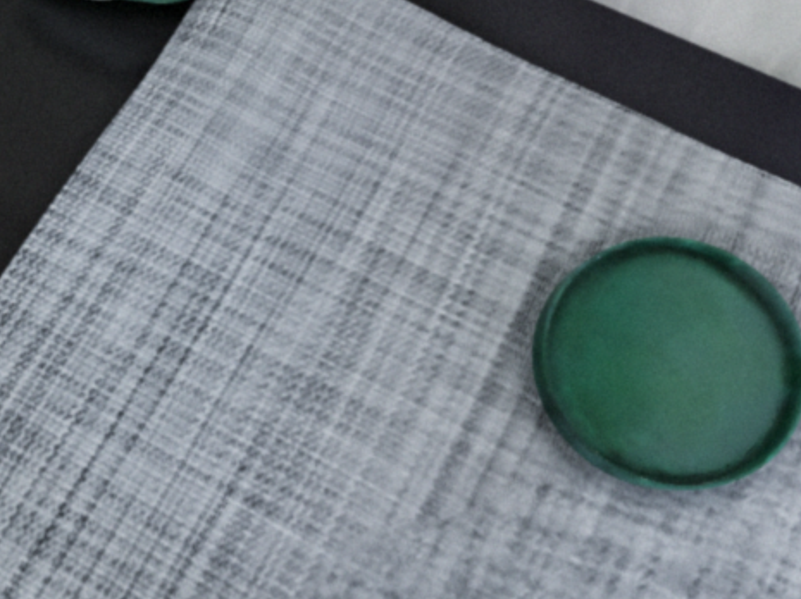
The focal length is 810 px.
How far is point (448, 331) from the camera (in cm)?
28.1
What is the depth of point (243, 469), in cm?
26.8
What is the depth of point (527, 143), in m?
0.30
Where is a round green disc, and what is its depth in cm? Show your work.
Location: (696, 408)
Edges: (670, 237), (670, 490)
Size in pixels = 490 - 237 = 253 px
Actual size ≈ 8.7 cm
Depth = focal length · actual size / size in pixels = 810 · 8.7 / 253 = 27.9 cm
